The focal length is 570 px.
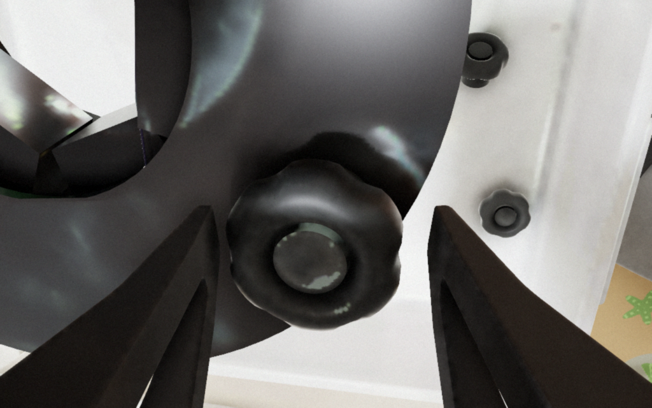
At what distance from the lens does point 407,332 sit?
44.6 centimetres

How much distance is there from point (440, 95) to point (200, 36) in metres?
0.05

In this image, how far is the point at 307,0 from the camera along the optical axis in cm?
11.0

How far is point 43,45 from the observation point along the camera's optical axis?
1.384 feet

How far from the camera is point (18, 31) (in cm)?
42.0

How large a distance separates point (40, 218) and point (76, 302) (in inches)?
1.05

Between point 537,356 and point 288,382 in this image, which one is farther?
point 288,382

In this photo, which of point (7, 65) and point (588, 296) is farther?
point (588, 296)

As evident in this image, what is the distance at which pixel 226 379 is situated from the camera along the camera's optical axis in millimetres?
501

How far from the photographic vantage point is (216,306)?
0.15 metres

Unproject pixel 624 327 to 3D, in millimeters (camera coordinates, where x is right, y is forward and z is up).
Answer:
(664, 1273, -274)

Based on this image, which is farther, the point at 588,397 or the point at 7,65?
the point at 7,65

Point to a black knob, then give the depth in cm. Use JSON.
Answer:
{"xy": [334, 233], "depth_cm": 10.8}

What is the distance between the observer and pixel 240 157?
12.8 cm

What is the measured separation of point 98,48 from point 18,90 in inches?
11.23

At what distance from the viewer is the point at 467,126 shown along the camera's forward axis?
0.40 meters

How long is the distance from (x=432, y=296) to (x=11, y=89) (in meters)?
0.12

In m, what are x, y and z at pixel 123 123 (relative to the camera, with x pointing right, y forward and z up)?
(-0.049, 0.138, 0.019)
